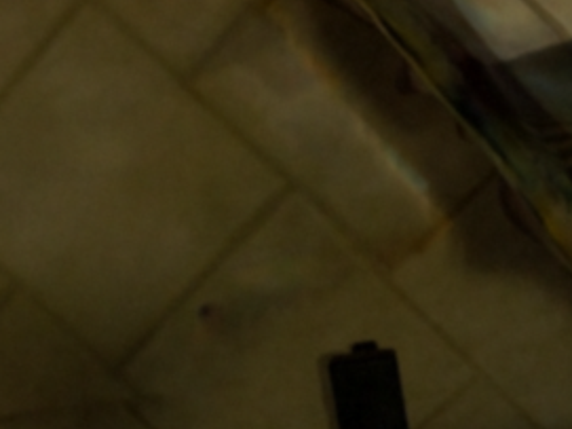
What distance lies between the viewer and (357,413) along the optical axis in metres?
1.160

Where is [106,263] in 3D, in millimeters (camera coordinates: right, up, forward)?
(-205, -56, 1275)

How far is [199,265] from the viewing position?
126.4cm

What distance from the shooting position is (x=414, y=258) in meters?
1.238

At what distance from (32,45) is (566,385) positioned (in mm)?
692

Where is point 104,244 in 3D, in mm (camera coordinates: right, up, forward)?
(-207, -34, 1271)

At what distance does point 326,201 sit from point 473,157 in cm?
16.2

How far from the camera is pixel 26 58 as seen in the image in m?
1.240

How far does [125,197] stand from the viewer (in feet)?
4.127

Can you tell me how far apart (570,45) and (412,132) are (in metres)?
0.575

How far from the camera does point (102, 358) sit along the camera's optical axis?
1297 millimetres

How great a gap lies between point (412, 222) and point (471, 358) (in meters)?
0.163

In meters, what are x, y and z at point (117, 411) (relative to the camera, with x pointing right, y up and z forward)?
(-0.198, -0.230, 1.307)

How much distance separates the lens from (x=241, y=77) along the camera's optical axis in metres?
1.220

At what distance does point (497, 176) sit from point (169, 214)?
35.6 cm

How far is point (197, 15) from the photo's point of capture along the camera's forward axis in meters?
1.212

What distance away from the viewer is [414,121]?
3.972 feet
